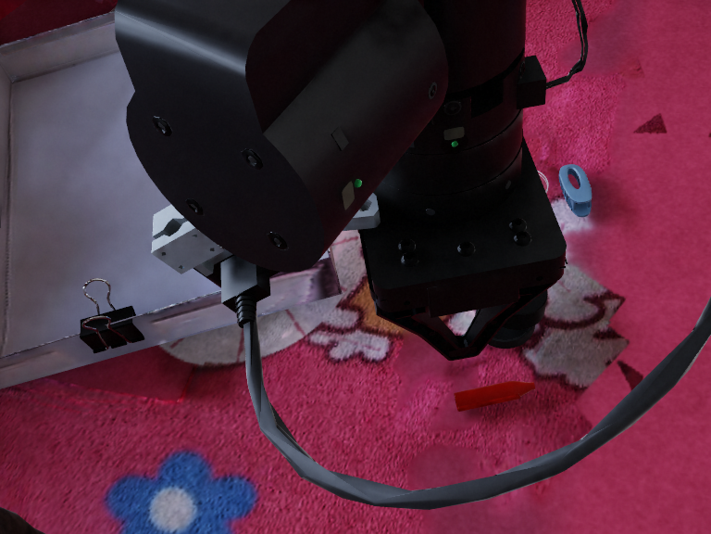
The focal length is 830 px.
Could you estimate how far the blue hair clip near (577, 197) is from the camera?
[A] 30.6cm [B] 13.0cm [C] 46.9cm [D] 19.9cm
[C] 46.9cm
Less than 40cm from the camera: is that where point (312, 262) is?
[A] Yes [B] No
[A] Yes
I want to know how far the red pointed cylinder near (509, 388) is from the camera.
[A] 41.1cm [B] 78.1cm
[A] 41.1cm
How far do you reckon the black binder clip near (118, 332) is from the red pointed cylinder near (509, 388)?
[A] 20.9cm [B] 5.1cm [C] 10.4cm [D] 2.5cm
[A] 20.9cm
camera to point (381, 315) distance pls
[A] 30.3cm [B] 60.0cm
[A] 30.3cm
